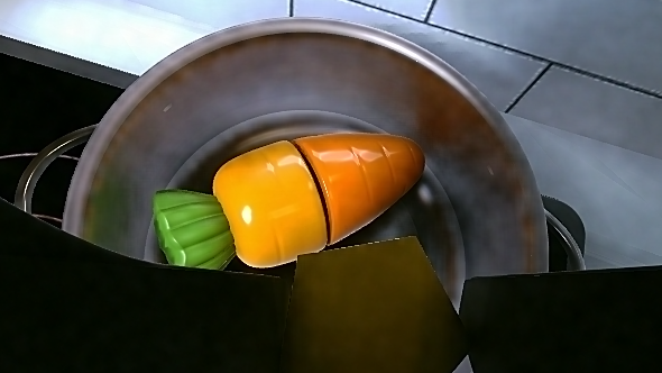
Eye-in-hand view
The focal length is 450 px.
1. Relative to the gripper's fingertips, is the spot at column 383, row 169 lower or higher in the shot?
higher
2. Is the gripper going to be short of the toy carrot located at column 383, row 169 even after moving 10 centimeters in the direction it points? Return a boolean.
false
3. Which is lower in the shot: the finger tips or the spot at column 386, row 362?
the spot at column 386, row 362
